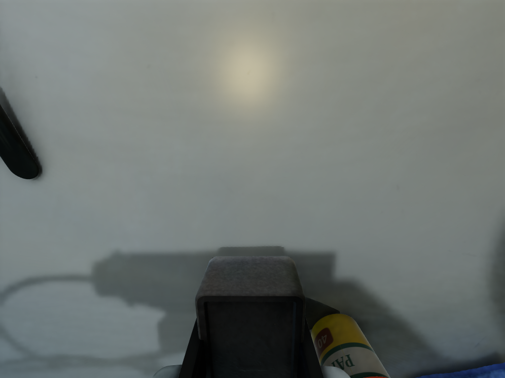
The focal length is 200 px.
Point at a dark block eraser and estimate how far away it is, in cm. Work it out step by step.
Pixel: (246, 291)
Endpoints: (196, 316), (304, 316)
Span in the image = 304 - 196 = 108 px
True span ~ 4.9 cm
Depth = focal length * true span / span in the image = 200 * 4.9 / 108 = 9.1 cm
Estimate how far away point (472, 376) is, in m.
0.168
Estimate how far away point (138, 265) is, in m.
0.148
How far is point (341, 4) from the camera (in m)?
0.110
